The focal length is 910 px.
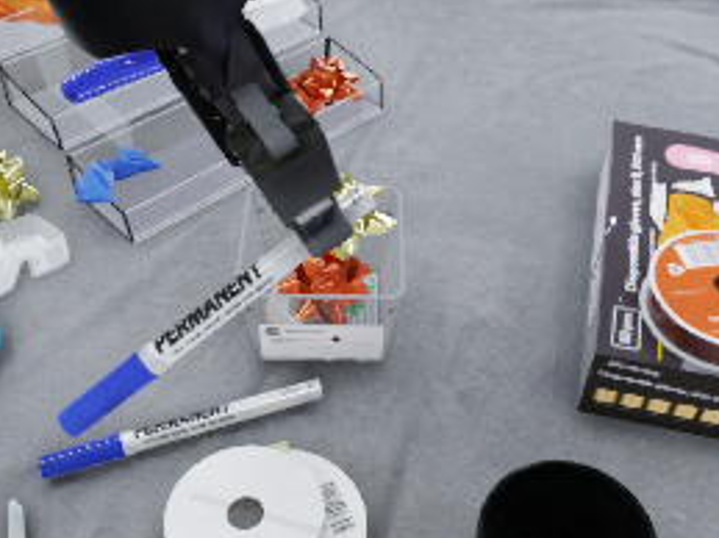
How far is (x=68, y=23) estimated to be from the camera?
0.974 ft

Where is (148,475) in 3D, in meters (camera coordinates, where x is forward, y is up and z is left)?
(0.541, -0.121, 0.122)

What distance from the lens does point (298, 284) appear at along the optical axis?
1.893 feet

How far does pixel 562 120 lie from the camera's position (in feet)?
2.59

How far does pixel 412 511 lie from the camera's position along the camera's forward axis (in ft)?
1.72

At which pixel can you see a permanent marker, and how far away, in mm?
[237, 292], 396 mm

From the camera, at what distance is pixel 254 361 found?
0.60 m

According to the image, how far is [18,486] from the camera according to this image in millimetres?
536

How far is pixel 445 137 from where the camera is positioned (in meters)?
0.77

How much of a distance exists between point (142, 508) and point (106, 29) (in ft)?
1.05

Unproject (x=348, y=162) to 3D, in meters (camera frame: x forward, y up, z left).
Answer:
(0.733, 0.085, 0.007)

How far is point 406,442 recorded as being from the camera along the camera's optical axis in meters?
0.56

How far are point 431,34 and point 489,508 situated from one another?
1.859 feet
